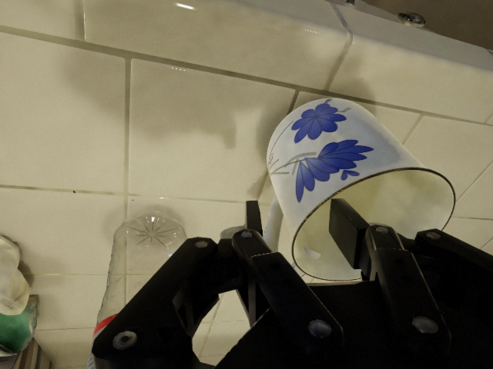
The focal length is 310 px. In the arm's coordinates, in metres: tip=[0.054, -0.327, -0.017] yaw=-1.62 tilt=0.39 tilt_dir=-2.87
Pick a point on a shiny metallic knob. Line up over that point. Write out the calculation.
Shiny metallic knob: at (416, 19)
Going straight down, the gripper lands at: (270, 158)
Gap right in the image ≈ 0.184 m
Gap up in the image ≈ 0.051 m
Image right, in the arm's axes = (cos(yaw), sin(yaw)) = (cos(-1.62), sin(-1.62)) = (-0.049, -0.999)
Image up, in the arm's axes = (-sin(yaw), cos(yaw)) = (0.999, -0.049)
Move = gap right · image right + gap up · image up = 0.184 · (-0.049, -0.999) + 0.051 · (0.999, -0.049) = (0.042, -0.186) m
Goal = tip + move = (0.054, -0.327) + (0.042, -0.186) = (0.096, -0.513) m
Distance to move = √(0.042² + (-0.186)²) = 0.191 m
Lined up before moving (within 0.02 m)? 0.191 ≥ 0.02, so no
